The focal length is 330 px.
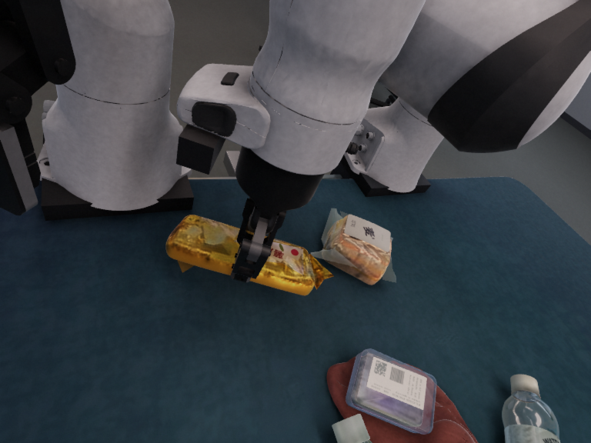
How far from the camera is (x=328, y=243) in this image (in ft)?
1.598

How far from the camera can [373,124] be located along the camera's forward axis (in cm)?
63.7

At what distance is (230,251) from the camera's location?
14.29 inches

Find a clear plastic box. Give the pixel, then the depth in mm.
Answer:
(372, 383), 351 mm

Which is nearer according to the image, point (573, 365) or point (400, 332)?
point (400, 332)

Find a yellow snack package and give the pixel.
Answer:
(220,240)

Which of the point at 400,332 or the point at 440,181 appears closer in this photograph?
the point at 400,332

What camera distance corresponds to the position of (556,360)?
522mm

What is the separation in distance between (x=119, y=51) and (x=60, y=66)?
22.9 cm

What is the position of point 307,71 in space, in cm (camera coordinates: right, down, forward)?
(0.7, -8.9, 19.7)

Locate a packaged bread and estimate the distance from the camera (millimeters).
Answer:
(346,249), 472 millimeters

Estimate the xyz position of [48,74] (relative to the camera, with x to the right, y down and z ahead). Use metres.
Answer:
(-0.076, -0.045, 0.102)

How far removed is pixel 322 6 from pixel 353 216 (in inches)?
13.98

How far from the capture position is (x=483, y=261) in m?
0.629

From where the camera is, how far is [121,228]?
0.420 metres

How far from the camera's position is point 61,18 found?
0.097 meters

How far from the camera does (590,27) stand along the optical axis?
17.9 cm

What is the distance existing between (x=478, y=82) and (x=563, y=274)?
69.6 cm

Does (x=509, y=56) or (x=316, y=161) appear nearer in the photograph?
(x=509, y=56)

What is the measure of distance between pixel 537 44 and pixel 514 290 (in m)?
0.545
